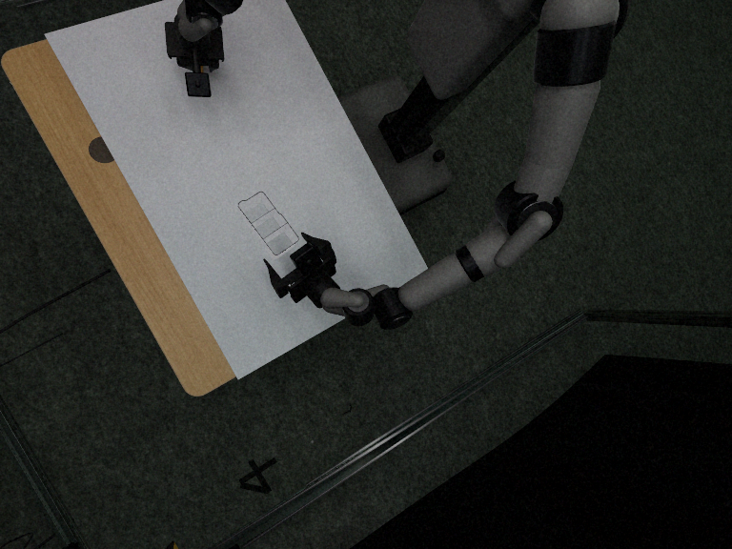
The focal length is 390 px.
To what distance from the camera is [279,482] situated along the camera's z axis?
144.6 centimetres

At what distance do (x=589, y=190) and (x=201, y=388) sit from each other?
1.907 m

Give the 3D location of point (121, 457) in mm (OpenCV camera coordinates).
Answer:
(-820, 615, 1323)

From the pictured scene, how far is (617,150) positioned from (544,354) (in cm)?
110.0

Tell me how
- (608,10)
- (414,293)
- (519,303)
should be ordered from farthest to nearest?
1. (519,303)
2. (414,293)
3. (608,10)

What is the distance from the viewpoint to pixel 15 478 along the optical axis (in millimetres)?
1244

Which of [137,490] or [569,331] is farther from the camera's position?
[569,331]

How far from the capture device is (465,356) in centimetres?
167.6

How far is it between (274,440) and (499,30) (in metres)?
1.408

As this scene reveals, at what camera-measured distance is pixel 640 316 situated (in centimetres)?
153.3

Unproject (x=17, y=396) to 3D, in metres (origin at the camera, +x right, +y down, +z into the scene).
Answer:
(-1.114, 0.392, 1.261)

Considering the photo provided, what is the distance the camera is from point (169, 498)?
1.350 m

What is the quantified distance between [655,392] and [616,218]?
2.861ft

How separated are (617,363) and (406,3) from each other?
6.032ft

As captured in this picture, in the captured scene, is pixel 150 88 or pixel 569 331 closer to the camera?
pixel 150 88

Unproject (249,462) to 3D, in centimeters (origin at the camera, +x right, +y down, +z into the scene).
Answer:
(-42.1, 67.9, 142.3)

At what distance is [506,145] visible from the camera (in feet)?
5.937

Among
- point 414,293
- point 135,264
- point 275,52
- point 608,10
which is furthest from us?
point 275,52

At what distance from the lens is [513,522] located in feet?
4.066

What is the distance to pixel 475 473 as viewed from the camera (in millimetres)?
1578

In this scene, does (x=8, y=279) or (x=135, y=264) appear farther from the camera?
(x=8, y=279)

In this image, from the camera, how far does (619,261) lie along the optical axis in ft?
6.321

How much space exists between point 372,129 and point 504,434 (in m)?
1.369
